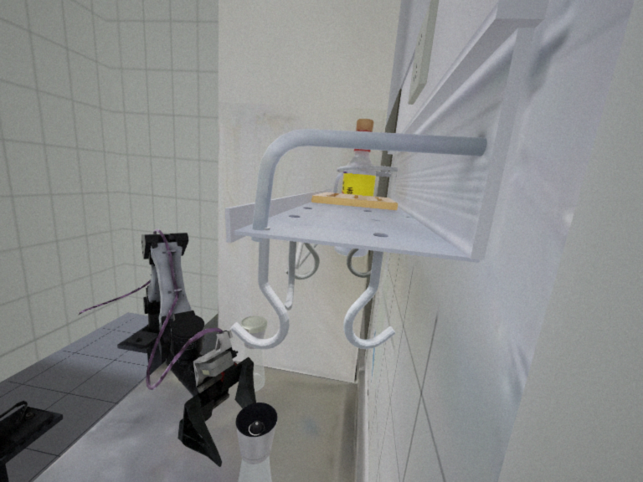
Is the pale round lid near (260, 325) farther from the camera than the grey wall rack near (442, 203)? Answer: yes
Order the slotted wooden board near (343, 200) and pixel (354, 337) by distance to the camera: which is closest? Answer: pixel (354, 337)
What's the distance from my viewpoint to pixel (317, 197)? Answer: around 35.0 cm
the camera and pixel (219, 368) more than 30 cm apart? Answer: yes
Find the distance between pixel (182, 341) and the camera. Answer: around 49.4 cm
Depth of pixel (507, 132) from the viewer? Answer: around 11.6 cm
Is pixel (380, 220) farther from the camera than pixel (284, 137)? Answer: yes
